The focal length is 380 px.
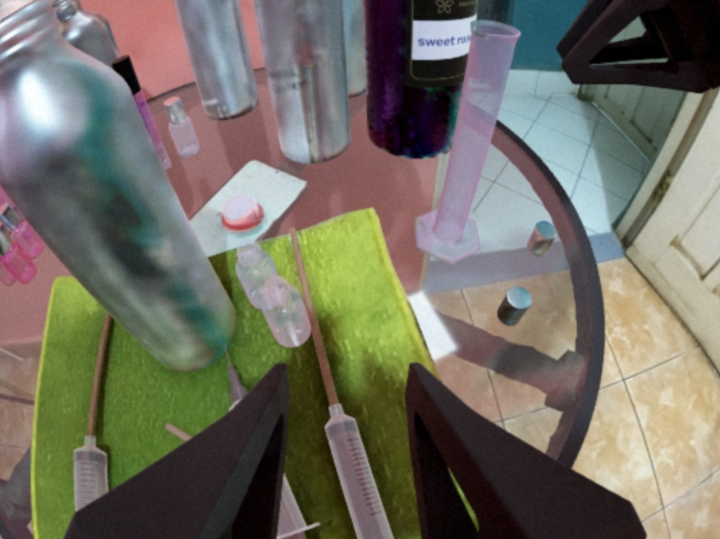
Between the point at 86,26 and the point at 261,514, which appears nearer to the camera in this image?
the point at 261,514

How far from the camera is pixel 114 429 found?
0.186 meters

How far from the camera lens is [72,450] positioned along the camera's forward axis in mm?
175

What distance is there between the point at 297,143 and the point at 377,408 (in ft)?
0.734

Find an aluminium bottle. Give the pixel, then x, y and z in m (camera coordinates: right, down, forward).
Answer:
(76,203), at (-0.096, -0.022, 0.101)

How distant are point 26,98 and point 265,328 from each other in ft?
0.605

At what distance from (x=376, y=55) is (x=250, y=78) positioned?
0.172 m

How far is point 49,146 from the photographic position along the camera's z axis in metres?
0.084

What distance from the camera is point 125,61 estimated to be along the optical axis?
0.237 metres

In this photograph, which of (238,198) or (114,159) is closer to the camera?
(114,159)

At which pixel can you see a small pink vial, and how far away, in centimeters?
(18, 262), 23.6 centimeters

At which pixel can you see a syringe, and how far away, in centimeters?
(347, 434), 17.7 centimeters

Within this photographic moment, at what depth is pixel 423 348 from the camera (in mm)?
221

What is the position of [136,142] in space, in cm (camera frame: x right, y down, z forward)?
(-8.1, -4.6, 11.5)

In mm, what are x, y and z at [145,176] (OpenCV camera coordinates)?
(-81, -35, 124)

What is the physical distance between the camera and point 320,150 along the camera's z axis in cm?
31.5

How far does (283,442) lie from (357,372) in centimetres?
12.0

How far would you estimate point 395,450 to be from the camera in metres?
0.186

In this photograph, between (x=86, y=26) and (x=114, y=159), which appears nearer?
(x=114, y=159)

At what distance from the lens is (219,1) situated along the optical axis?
27.6cm

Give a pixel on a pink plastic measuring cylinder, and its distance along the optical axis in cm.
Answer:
(482, 90), 16.1 cm
